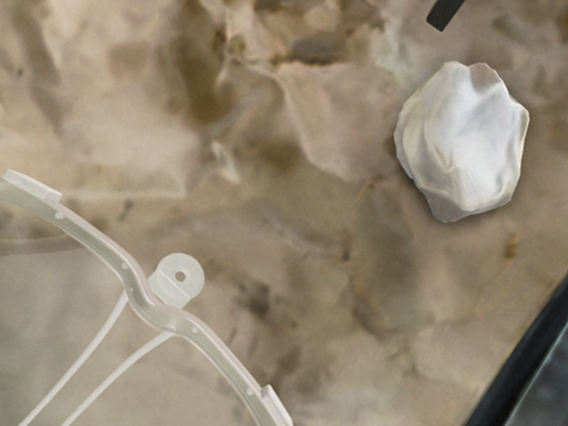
Q: Straight-line distance, the surface at <57, 64> to the surface at <131, 12>?
A: 3.9 cm.
Q: Straight-line distance, the surface at <247, 290> to the surface at <256, 118>?
A: 7.5 cm.
Q: Straight-line distance, the surface at <106, 84> to the surface at <166, 56>?
A: 2.9 cm.
Q: Range to the surface at <553, 304>?
A: 23.1 cm.
Q: What is the distance between the camera and the surface at <256, 118>?
A: 22.9 cm.
